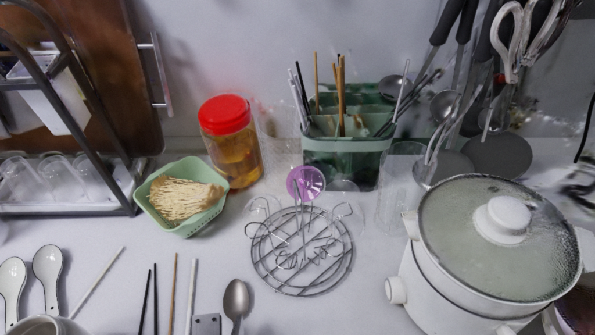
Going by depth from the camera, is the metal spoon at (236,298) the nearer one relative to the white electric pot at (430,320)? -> No
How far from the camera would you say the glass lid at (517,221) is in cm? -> 34.5 centimeters, roughly.
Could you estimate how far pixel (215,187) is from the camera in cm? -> Estimated at 55.1 centimeters.
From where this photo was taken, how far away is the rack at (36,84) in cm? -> Roughly 42.2 centimeters.
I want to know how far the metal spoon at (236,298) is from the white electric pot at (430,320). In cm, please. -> That's roughly 26.1 centimeters.
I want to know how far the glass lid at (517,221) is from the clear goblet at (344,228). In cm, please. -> Looks like 21.6 centimeters.
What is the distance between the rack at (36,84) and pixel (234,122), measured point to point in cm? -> I get 25.0 centimeters.
